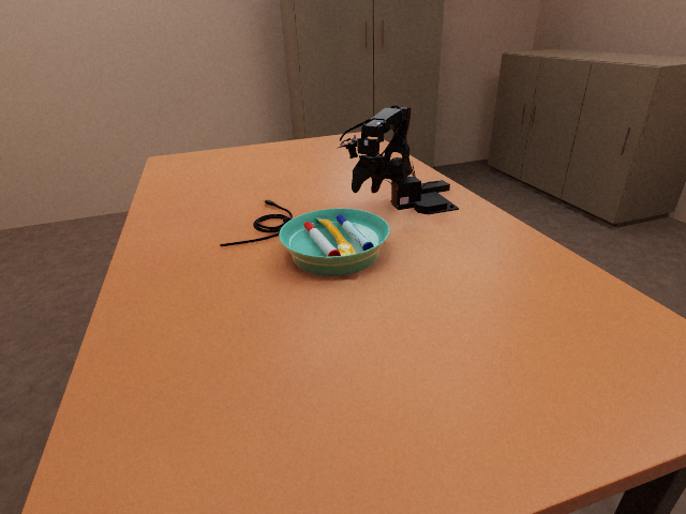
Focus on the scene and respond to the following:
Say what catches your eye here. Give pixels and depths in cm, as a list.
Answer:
- blue-capped white marker [351, 229]: 71.1 cm
- red-capped white marker [325, 245]: 66.2 cm
- coiled black cable [256, 226]: 82.7 cm
- yellow packet [346, 250]: 65.1 cm

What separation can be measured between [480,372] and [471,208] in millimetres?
474

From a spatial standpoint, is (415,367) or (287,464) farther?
(415,367)

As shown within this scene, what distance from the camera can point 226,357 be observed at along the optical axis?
20.16 inches

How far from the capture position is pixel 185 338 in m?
0.545

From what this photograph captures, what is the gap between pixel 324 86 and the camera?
2.482 m

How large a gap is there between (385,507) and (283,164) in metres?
0.994

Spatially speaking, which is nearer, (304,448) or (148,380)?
(304,448)

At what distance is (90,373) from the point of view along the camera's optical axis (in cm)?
49.8

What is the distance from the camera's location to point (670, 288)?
1.860 m

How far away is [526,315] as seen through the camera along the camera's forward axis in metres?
0.557

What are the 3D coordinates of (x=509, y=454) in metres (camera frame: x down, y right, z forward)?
(0.181, 0.153, 0.383)

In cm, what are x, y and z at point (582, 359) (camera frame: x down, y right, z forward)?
(11.8, 27.7, 48.3)

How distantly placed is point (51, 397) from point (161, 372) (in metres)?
1.302

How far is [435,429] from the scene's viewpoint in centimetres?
40.9

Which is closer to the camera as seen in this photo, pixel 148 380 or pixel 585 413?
pixel 585 413

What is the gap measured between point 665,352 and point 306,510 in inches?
17.30

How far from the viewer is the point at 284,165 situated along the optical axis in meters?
1.188
